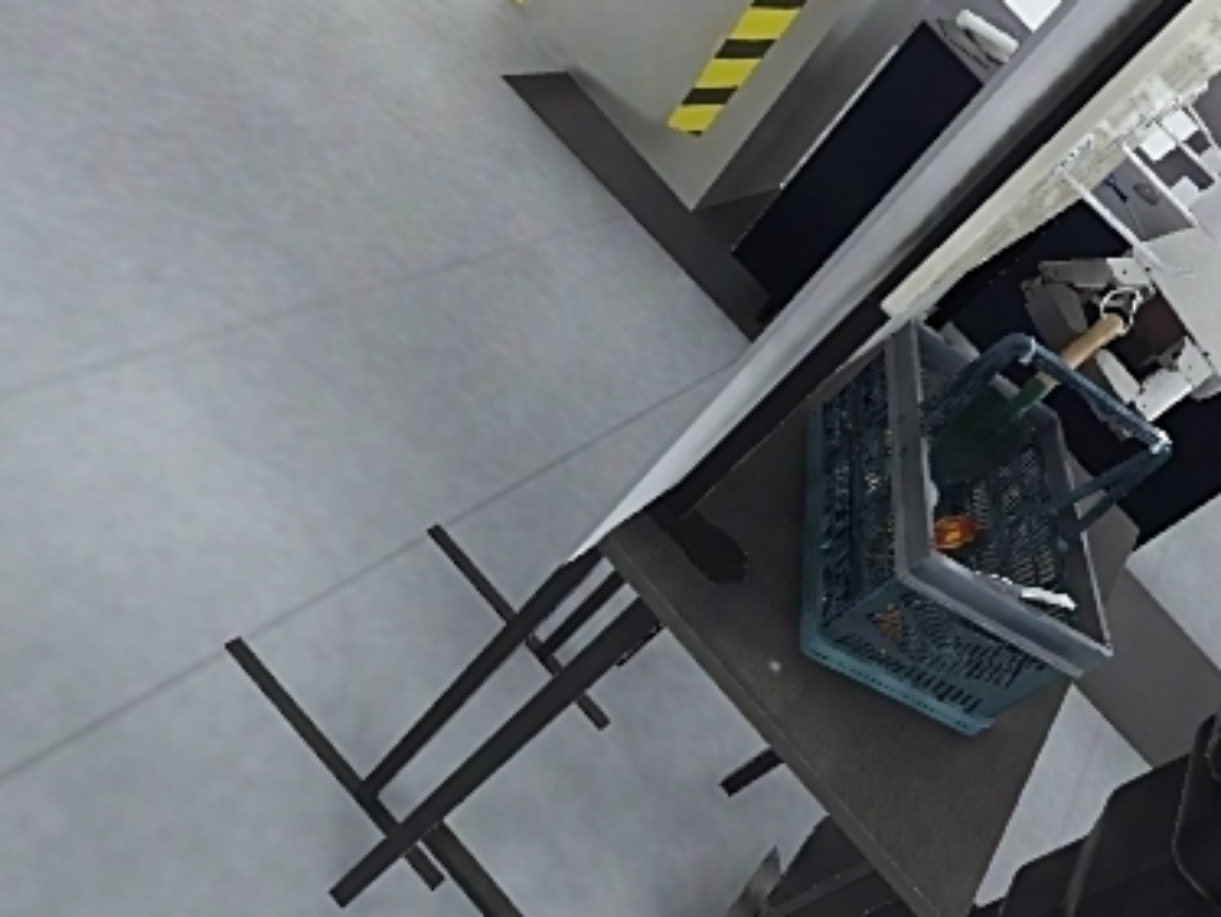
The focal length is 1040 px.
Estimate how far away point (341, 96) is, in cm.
228.9
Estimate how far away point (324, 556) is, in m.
1.624
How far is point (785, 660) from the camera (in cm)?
82.7
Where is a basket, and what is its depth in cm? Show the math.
Location: (847, 624)
Edges: (911, 707), (1020, 333)
Size in the image = √((1020 - 911)² + (707 - 333)²) = 390 px
Real size ≈ 32.1 cm
Depth = focal length · real size / size in the image = 1040 · 32.1 / 390 = 85.6 cm
